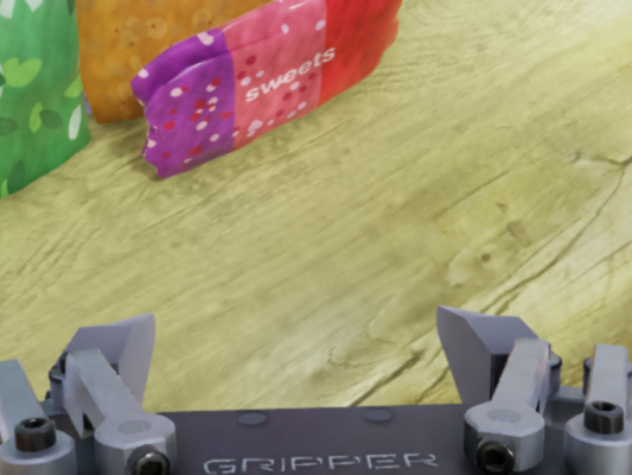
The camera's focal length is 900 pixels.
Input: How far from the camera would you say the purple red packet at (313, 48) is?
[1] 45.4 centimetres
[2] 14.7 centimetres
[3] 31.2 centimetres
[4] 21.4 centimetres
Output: [1] 45.4 centimetres
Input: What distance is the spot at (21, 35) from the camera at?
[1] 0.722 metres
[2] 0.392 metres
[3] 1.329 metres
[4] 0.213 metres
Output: [2] 0.392 metres
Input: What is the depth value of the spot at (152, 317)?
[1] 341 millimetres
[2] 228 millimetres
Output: [2] 228 millimetres
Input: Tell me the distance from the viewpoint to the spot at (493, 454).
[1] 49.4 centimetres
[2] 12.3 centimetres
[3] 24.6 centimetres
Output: [2] 12.3 centimetres
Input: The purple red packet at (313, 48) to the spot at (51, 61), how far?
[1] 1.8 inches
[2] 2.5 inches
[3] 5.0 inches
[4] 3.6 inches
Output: [3] 5.0 inches
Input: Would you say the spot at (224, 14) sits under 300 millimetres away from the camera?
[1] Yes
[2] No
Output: [2] No
